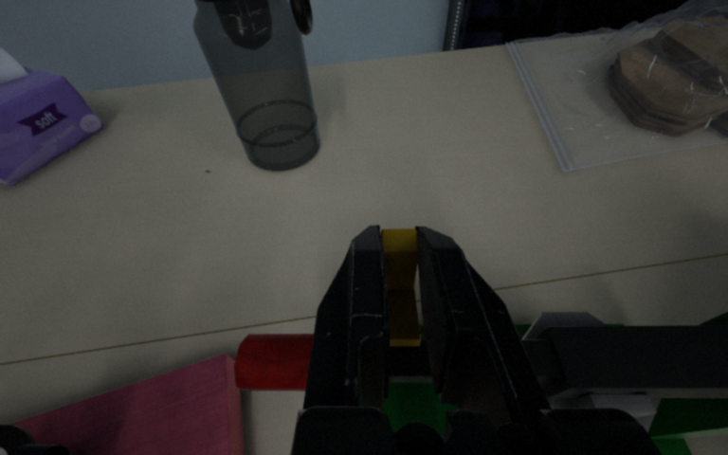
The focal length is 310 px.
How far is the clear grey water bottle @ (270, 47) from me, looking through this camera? About 22.5 centimetres.
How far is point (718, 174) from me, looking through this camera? About 28.3 centimetres.
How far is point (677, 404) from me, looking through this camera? About 13.4 centimetres.
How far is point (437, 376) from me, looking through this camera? About 7.2 centimetres.
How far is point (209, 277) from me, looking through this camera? About 23.8 centimetres.
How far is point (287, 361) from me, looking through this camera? About 10.4 centimetres.
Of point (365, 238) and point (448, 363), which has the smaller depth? Point (448, 363).
